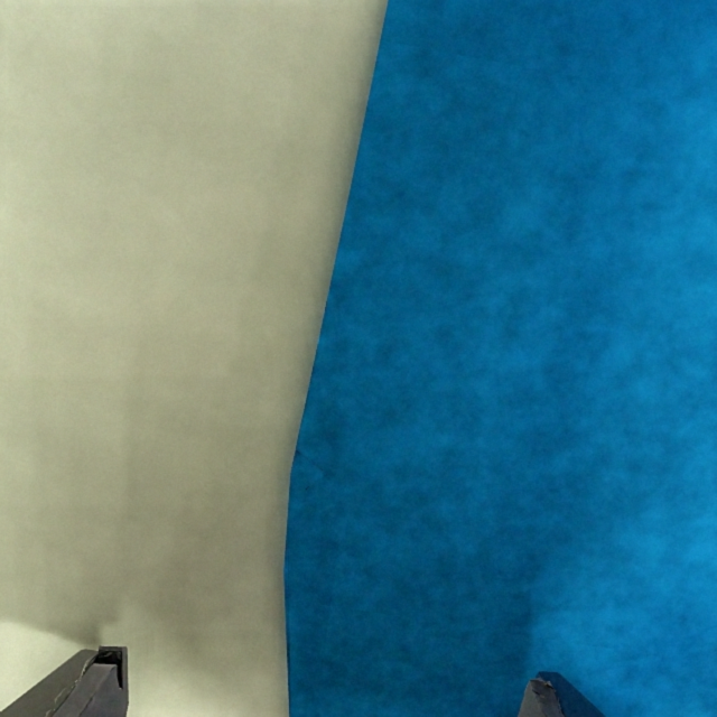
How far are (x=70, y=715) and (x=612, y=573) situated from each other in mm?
61

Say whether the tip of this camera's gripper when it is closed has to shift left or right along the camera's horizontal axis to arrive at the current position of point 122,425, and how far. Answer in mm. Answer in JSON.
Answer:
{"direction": "left", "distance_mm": 22}

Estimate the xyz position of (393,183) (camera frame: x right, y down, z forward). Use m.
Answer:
(0.003, -0.017, 0.078)

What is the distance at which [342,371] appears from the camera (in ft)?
0.281

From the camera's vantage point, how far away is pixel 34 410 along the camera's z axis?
3.55 inches

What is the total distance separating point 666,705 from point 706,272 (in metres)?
0.058

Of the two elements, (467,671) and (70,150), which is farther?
(467,671)

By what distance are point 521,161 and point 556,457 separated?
0.108ft

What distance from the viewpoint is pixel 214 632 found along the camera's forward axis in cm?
10.2

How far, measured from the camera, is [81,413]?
0.090 metres

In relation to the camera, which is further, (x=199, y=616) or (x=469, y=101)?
(x=199, y=616)

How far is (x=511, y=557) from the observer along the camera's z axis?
0.095m

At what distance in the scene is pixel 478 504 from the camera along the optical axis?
3.61 inches

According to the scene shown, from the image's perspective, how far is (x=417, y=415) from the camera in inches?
3.44

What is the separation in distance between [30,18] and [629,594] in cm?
9.0

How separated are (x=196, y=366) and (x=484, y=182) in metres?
0.036

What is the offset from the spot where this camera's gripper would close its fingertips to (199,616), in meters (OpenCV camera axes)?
(-0.016, -0.008, 0.008)

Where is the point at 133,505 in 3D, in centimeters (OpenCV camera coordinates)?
(-2.7, 1.7, 9.5)

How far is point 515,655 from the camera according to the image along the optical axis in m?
0.101

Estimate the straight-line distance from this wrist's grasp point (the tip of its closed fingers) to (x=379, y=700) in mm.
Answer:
14

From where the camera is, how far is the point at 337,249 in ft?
0.265

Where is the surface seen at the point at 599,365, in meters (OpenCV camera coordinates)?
(0.026, 0.001, 0.084)

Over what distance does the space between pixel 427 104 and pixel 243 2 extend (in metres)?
0.019

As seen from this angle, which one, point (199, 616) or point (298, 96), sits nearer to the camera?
point (298, 96)
